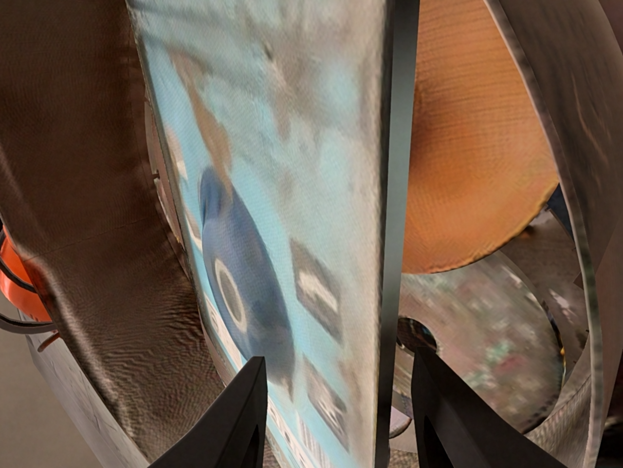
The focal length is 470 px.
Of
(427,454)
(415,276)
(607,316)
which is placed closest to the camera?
(607,316)

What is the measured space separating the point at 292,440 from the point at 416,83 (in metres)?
0.124

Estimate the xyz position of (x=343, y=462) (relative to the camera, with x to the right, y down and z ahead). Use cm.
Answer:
(0.8, 5.9, 12.2)

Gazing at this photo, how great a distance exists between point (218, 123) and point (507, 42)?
81mm

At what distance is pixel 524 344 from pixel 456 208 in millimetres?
53

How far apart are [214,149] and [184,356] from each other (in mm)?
201

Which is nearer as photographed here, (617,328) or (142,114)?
(617,328)

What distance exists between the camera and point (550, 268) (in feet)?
0.463

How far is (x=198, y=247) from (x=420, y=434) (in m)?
0.133

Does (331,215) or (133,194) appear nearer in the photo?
(331,215)

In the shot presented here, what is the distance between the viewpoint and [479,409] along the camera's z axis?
77 mm

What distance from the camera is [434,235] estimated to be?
0.147m

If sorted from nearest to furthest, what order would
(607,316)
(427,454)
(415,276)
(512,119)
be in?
(607,316)
(427,454)
(512,119)
(415,276)

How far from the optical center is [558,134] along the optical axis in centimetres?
6.2

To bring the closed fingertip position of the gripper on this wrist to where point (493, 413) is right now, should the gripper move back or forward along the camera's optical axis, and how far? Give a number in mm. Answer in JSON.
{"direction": "back", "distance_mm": 35}

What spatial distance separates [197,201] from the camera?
0.178 metres

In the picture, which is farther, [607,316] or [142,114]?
[142,114]

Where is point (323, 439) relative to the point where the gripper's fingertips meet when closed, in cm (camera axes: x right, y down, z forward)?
(-0.3, 2.5, 2.0)

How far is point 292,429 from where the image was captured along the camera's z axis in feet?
0.524

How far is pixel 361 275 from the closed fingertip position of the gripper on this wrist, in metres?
0.040

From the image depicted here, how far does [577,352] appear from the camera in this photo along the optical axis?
148 mm

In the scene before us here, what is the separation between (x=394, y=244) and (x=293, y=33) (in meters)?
0.037

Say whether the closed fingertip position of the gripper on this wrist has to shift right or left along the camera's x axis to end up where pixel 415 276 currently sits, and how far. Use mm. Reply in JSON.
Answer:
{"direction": "right", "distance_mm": 31}

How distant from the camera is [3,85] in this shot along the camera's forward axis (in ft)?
0.770

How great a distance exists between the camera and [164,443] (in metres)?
0.263

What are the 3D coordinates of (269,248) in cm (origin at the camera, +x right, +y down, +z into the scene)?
(-1.1, 0.4, 12.1)

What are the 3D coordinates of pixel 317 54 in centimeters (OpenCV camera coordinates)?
(0.1, -2.7, 7.1)
